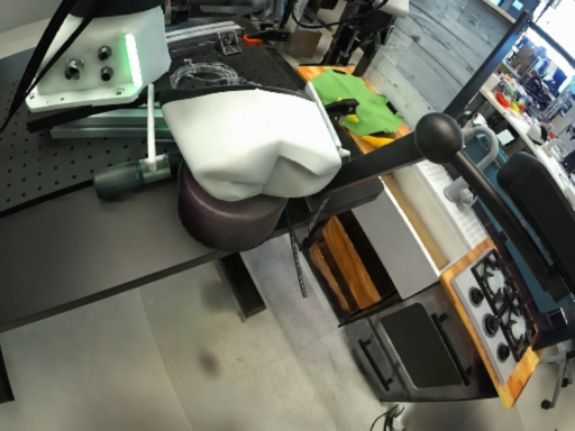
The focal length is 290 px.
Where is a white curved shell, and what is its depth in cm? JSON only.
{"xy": [299, 156], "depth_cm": 23.1}
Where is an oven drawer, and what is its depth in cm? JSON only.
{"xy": [382, 368], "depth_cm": 85.6}
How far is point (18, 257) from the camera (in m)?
0.24
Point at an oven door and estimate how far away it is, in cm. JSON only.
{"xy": [408, 328], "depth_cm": 74.1}
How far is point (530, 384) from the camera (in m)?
1.12
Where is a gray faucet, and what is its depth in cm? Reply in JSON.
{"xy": [494, 148], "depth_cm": 56.9}
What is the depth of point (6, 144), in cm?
28.3
